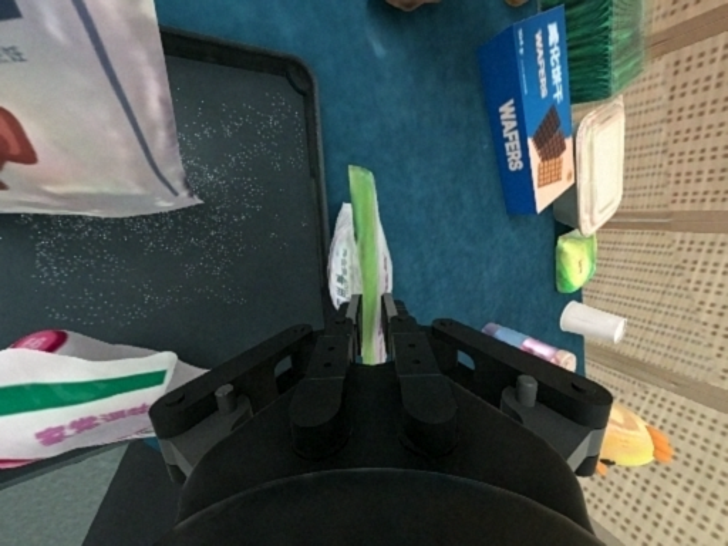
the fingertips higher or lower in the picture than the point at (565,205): lower
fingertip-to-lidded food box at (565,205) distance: 0.435 m
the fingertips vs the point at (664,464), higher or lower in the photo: higher
